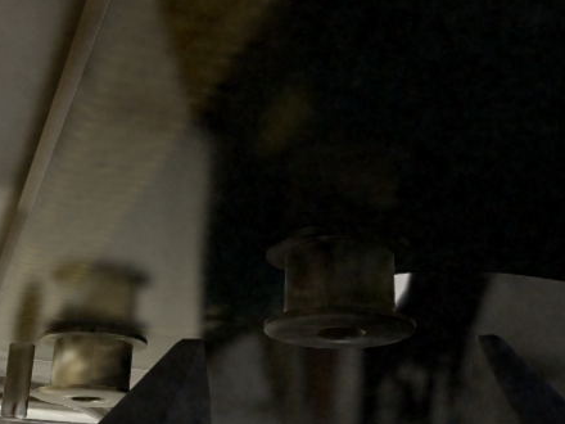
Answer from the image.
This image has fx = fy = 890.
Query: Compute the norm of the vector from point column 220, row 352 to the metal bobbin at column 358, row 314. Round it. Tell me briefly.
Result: Looks like 7 cm.
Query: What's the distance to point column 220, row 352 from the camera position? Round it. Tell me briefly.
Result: Roughly 18 cm from the viewpoint.
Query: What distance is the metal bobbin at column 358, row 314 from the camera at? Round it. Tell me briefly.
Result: Somewhere near 11 cm.
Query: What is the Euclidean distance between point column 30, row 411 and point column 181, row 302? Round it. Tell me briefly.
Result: Estimated: 16 cm.
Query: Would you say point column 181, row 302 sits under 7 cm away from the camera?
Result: No.
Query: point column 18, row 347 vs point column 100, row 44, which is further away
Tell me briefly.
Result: point column 18, row 347
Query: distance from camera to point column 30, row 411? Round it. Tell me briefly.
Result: About 29 cm from the camera.
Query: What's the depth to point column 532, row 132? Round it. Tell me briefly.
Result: The depth is 9 cm.
